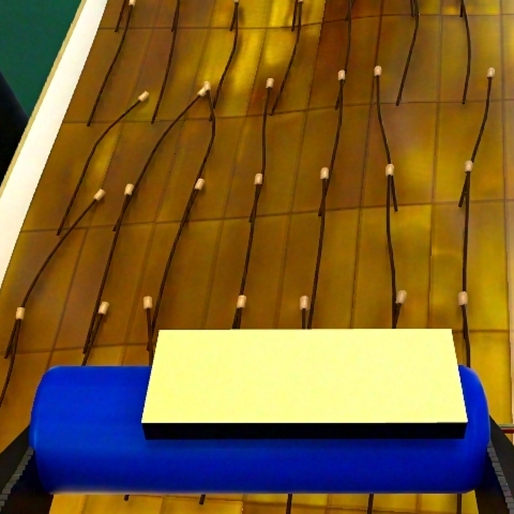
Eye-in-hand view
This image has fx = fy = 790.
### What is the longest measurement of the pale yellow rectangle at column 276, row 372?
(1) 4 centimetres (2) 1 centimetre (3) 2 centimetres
(1)

